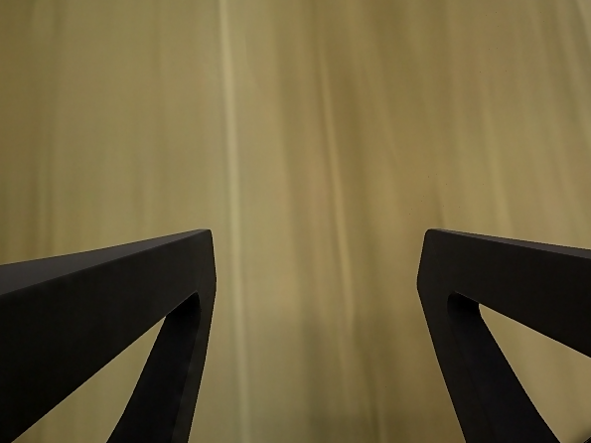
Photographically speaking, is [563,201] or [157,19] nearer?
[563,201]

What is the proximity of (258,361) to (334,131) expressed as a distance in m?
0.106

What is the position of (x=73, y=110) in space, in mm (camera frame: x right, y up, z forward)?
(-114, 57, 186)

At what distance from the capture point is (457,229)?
15.3 cm

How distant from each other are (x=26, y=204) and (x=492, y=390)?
206 mm

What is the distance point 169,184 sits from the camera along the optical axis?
172 millimetres

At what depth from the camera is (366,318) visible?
15.0 cm

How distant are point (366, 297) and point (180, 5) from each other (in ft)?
0.571

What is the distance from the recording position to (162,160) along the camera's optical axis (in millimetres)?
175

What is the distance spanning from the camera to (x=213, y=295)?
0.076 meters

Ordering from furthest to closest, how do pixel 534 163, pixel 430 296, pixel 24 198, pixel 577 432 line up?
pixel 24 198 > pixel 534 163 > pixel 577 432 > pixel 430 296

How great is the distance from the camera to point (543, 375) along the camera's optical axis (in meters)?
0.139

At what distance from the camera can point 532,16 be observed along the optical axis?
0.552 feet

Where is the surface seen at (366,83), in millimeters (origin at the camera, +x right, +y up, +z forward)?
(32, 63, 171)

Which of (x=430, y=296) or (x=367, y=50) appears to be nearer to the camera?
(x=430, y=296)

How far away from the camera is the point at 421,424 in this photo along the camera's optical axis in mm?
140

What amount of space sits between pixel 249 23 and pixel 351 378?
173mm

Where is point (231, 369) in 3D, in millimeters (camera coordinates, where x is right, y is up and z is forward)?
(-27, -62, 152)

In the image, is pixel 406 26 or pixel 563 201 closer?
pixel 563 201

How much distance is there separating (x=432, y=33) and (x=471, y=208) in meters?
0.084

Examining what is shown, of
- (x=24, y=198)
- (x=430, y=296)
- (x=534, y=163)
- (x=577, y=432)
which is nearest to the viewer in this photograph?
(x=430, y=296)

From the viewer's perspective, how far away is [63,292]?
0.091ft

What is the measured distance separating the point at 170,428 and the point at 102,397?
0.131 m
